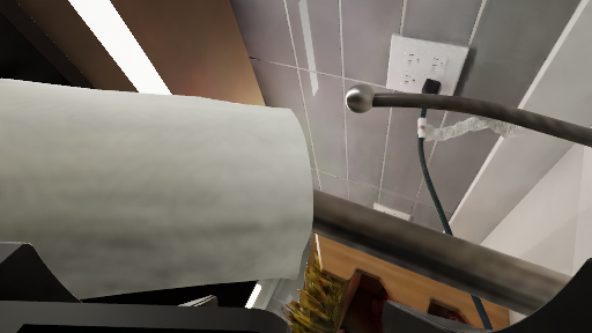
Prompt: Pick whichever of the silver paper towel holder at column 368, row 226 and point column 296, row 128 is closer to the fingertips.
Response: Pretty sure it's the silver paper towel holder at column 368, row 226.

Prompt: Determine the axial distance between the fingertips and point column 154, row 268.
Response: Estimated 1.0 centimetres.

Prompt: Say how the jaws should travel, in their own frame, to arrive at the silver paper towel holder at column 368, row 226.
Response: The TCP reaches the silver paper towel holder at column 368, row 226 after a tool-frame translation of 3.6 centimetres right, 1.4 centimetres up and 4.0 centimetres forward.

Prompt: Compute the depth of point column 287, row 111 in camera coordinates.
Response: The depth is 21.7 centimetres.

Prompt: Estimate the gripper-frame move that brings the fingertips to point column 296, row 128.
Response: Measured from the fingertips in the gripper's frame, point column 296, row 128 lies 0.3 centimetres left, 5.8 centimetres up and 7.0 centimetres forward.

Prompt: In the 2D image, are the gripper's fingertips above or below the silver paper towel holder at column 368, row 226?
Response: The gripper's fingertips appear below the silver paper towel holder at column 368, row 226 in the 2D image.

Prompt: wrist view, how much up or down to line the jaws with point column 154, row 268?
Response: I'd say 1.1 centimetres up.

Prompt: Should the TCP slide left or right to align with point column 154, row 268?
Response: Left!

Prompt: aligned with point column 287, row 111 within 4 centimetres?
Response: No.

